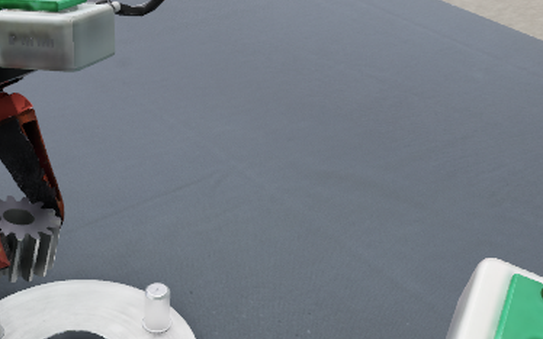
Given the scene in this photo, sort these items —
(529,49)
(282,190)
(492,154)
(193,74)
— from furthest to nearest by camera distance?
(529,49), (193,74), (492,154), (282,190)

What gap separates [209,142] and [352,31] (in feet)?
0.952

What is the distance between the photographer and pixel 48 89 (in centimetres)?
69.6

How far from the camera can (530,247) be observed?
1.844 ft

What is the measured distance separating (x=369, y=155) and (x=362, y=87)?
0.123 meters

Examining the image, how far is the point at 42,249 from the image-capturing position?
0.391m

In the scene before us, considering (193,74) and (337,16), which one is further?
(337,16)

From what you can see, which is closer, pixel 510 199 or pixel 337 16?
pixel 510 199

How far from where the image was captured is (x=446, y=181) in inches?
24.58

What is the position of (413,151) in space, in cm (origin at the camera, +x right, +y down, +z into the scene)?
(11.6, -1.5, 65.9)

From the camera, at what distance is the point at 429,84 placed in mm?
768

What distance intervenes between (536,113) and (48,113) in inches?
17.06

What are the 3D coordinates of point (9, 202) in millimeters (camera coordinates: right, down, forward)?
(-134, 17, 404)

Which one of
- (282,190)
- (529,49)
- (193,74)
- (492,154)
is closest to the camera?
(282,190)

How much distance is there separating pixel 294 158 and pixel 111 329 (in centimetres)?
23.8

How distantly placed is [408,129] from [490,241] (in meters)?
0.156

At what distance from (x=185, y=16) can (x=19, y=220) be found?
497 mm

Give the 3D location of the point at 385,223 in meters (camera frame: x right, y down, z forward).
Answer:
(0.081, 0.039, 0.570)

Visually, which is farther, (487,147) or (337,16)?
(337,16)

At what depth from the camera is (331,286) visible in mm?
507

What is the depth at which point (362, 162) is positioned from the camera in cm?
63.7

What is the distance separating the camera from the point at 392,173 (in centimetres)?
62.8

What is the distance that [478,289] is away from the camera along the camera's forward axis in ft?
0.758
